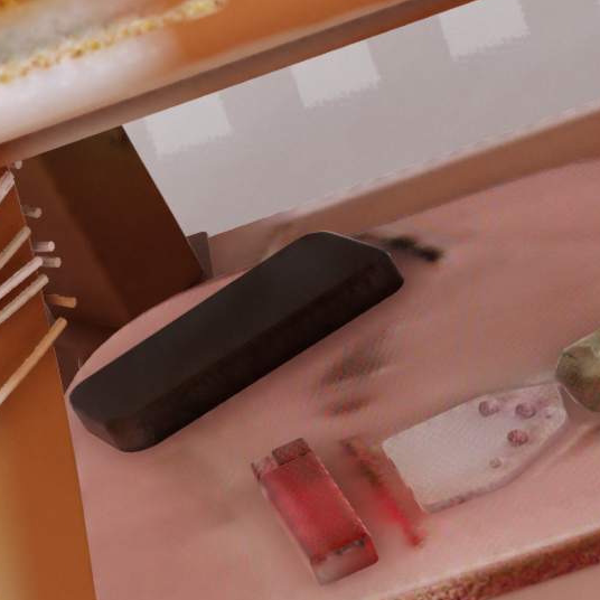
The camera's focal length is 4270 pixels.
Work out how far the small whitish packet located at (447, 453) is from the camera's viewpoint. around 1.38 m
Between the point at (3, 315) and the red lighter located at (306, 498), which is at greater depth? the red lighter located at (306, 498)
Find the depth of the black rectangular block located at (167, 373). around 1.47 m
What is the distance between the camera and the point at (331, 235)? around 1.52 m
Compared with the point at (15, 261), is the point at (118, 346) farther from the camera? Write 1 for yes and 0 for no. 1
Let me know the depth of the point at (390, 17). around 1.14 m
